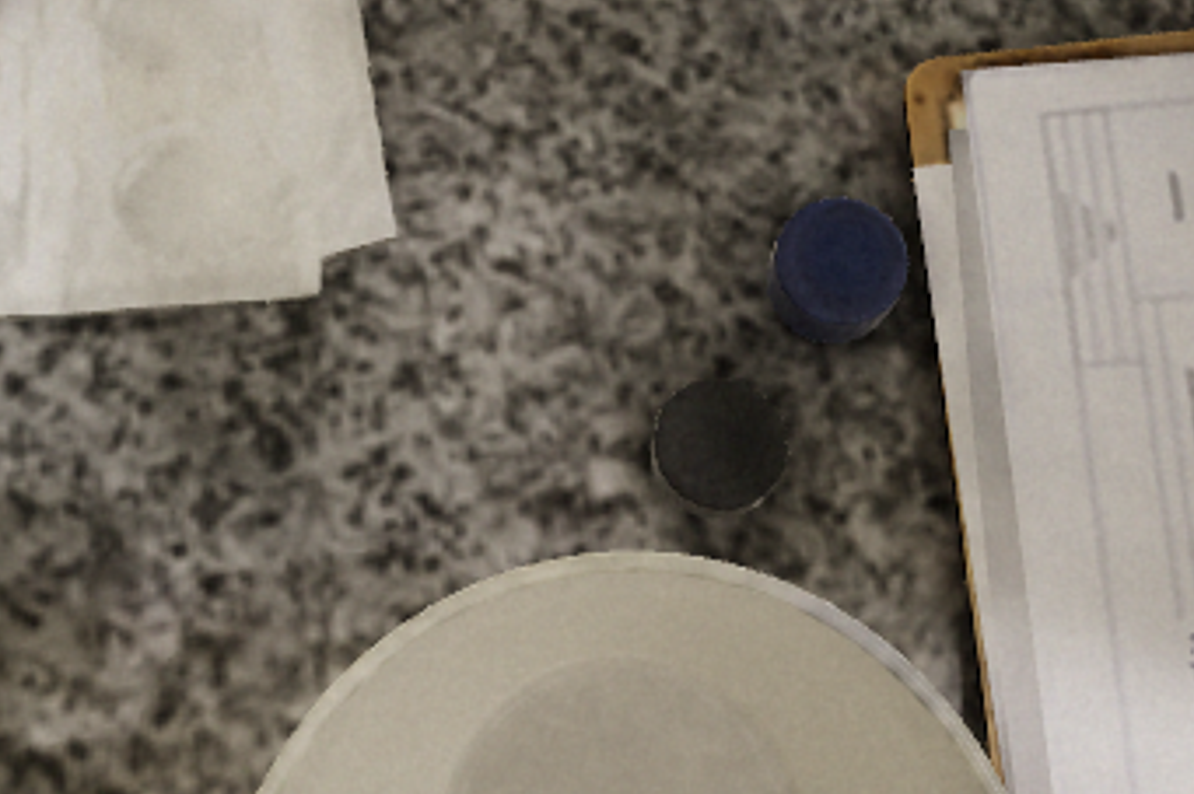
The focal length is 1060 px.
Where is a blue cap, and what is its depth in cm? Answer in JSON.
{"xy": [814, 292], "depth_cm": 19.8}
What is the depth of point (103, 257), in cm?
20.5
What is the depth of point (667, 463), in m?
0.191
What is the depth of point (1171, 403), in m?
0.198
